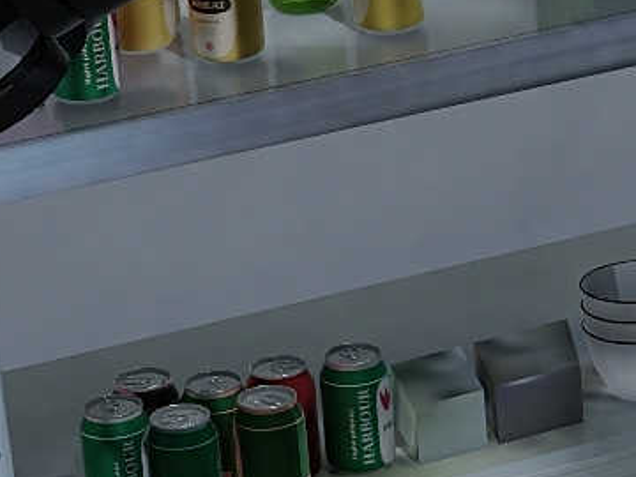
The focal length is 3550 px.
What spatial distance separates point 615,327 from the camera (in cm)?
341.1

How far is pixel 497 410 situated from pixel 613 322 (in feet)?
0.476

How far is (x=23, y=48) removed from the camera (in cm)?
257.2

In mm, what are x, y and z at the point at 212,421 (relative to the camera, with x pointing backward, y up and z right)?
(-3267, -168, -97)

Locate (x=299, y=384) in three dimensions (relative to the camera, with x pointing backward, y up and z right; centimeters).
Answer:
(-329.5, -13.5, -1.7)

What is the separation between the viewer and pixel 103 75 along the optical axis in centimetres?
308.7

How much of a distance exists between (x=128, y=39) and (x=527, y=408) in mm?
556

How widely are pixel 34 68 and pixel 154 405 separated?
762 millimetres

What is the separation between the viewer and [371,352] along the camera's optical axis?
333.6 cm

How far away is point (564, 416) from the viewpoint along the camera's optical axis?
3.407 m

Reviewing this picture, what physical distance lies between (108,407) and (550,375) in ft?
1.426

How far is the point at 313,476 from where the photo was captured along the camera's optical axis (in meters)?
3.327

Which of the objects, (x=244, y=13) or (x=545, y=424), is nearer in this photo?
(x=244, y=13)

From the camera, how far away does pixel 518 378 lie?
3376mm

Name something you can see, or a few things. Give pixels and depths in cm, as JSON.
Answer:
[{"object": "grey-green box", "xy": [437, 394], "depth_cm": 335.5}, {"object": "dark grey box", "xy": [529, 377], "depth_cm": 337.8}]

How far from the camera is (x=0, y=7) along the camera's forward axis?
8.357 feet
